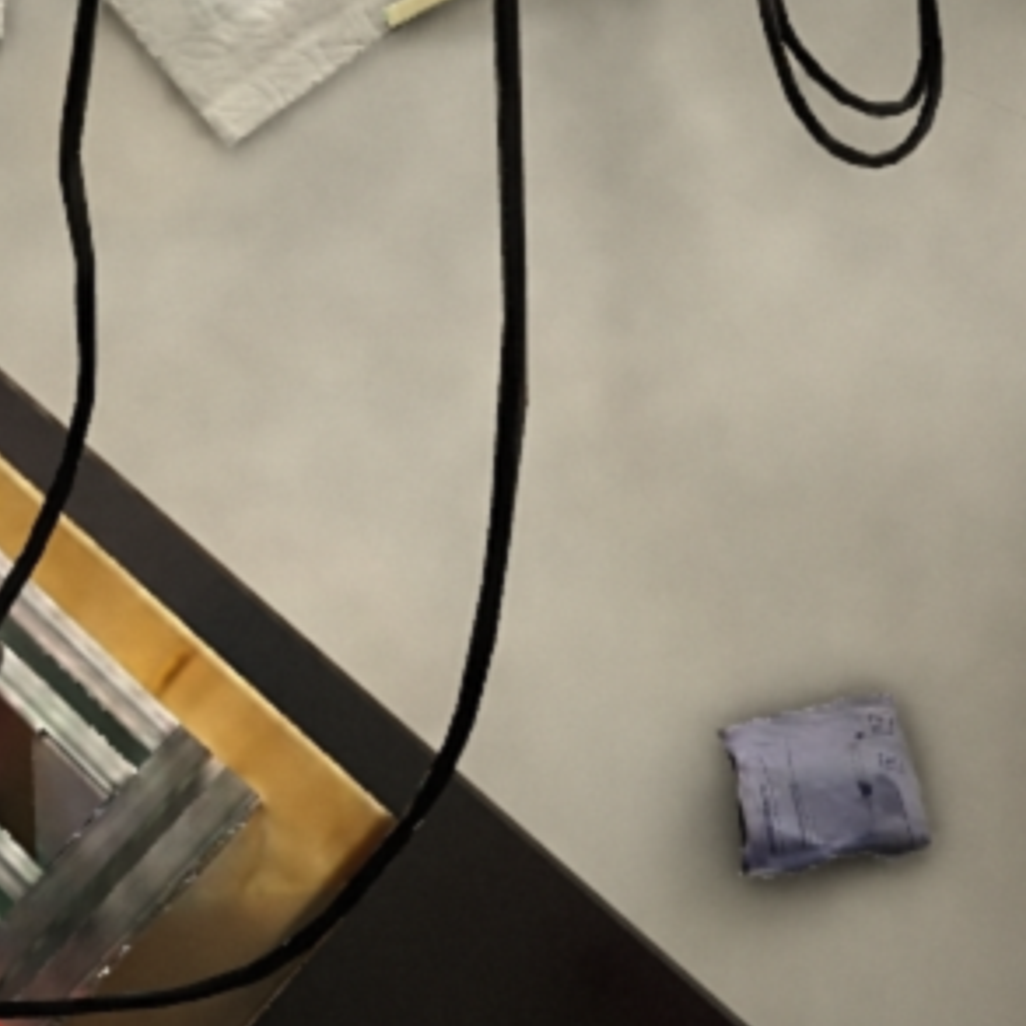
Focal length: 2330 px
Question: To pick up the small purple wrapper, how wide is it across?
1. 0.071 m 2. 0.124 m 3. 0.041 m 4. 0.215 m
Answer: 1. 0.071 m

